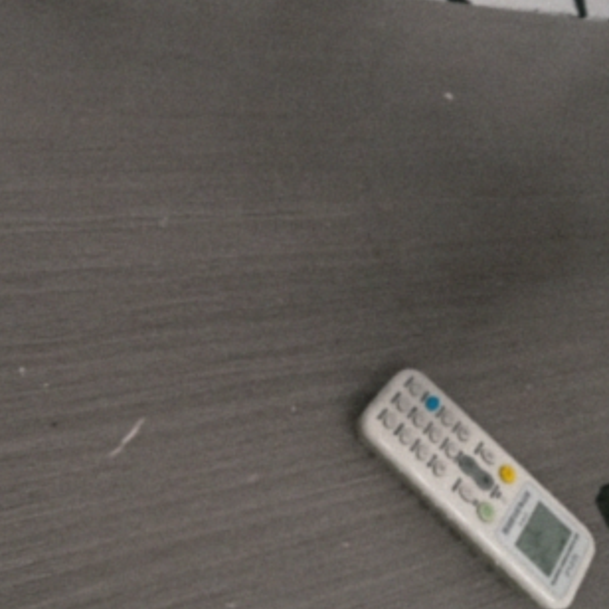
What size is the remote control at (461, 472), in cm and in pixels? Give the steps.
Physical size ≈ 13.2 cm
Endpoints: (377, 393), (579, 585)
Size in the image = √((579 − 377)² + (585 − 393)²) = 279 px
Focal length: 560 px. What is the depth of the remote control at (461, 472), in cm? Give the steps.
Distance = focal length × physical size ÷ size in the image = 560 × 13.2 ÷ 279 = 26.5 cm
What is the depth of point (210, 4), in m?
0.388
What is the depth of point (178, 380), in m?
0.274
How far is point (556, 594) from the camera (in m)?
0.262
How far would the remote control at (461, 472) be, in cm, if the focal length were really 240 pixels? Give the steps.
Distance = focal length × physical size ÷ size in the image = 240 × 13.2 ÷ 279 = 11.4 cm
